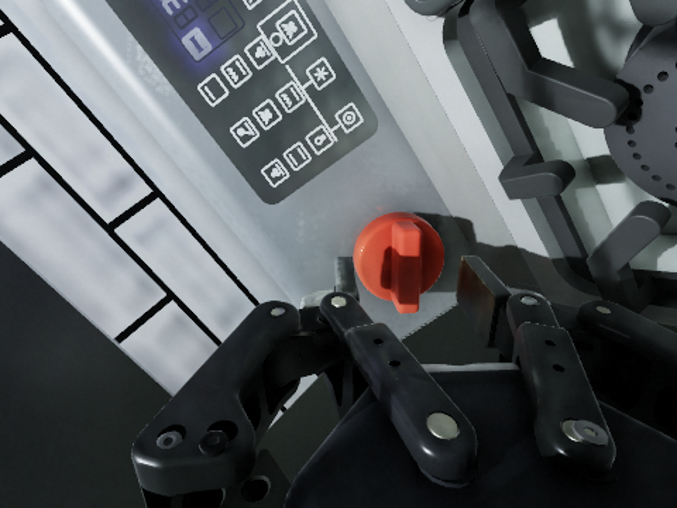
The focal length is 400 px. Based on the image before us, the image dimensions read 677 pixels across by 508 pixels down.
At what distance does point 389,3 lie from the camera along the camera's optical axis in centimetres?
13.7

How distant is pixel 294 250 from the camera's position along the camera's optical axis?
18.7 centimetres

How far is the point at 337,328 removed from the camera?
111mm

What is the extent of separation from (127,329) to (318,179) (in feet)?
0.357

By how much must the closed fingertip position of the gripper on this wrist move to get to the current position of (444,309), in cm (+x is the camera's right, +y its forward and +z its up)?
(2.6, 3.6, -2.0)

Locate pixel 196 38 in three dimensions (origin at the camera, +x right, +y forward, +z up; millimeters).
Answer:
(-55, 154, 84)

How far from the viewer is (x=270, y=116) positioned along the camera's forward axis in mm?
166

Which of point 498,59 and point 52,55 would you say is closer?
point 498,59

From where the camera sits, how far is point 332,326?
117mm

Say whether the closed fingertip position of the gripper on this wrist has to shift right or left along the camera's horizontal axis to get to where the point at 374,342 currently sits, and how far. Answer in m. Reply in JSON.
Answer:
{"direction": "left", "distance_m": 0.021}

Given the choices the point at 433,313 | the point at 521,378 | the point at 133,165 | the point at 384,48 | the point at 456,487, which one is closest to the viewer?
the point at 456,487

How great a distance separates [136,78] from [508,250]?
0.570 ft

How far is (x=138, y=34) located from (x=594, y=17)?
15.9cm

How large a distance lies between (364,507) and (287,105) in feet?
0.482

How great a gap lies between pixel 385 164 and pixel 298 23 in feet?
0.218

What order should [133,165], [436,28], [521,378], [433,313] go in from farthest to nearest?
[433,313] > [133,165] > [436,28] > [521,378]

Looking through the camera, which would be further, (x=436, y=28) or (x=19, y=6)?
(x=19, y=6)

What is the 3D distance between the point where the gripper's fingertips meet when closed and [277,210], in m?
0.065

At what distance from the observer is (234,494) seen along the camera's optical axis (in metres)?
0.076

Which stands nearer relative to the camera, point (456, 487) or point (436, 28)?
point (456, 487)

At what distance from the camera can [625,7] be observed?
0.382ft

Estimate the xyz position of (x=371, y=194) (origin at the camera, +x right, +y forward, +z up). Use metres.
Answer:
(0.015, 0.182, 0.028)

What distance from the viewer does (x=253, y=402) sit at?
3.95 inches

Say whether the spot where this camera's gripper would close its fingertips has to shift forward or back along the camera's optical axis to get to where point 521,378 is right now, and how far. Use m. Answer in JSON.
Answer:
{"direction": "back", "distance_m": 0.077}

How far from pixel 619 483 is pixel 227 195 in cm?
16.0

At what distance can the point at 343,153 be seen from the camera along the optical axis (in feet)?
0.572

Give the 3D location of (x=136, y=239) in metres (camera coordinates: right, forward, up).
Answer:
(-0.091, 0.177, 0.007)
